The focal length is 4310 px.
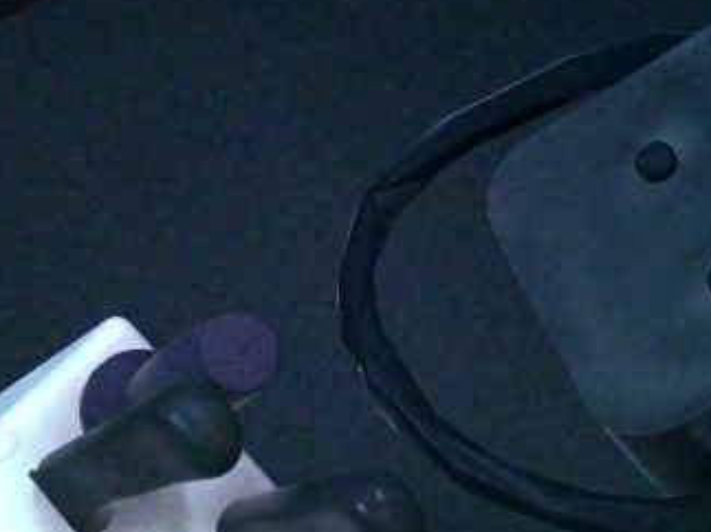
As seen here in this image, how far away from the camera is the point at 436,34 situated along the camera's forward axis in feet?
3.31

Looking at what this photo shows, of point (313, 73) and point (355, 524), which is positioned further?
point (313, 73)

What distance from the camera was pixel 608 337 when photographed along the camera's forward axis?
1.724 feet

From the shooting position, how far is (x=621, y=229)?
0.53m

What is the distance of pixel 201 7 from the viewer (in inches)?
40.04

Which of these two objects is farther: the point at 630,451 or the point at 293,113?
the point at 293,113

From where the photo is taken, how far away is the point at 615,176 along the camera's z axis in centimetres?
53.5

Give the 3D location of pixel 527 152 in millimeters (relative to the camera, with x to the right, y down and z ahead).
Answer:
(21, -14, 541)

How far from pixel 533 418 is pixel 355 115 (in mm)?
96

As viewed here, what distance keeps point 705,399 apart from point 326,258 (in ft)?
1.49

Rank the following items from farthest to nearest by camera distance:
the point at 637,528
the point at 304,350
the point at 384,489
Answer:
the point at 304,350, the point at 384,489, the point at 637,528

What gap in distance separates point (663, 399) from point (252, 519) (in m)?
0.26

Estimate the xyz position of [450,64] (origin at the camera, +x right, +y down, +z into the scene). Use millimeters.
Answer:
(22, -47, 1003)

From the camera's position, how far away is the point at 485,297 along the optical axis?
0.96 m

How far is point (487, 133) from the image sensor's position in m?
0.55

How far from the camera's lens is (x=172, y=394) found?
2.400 feet
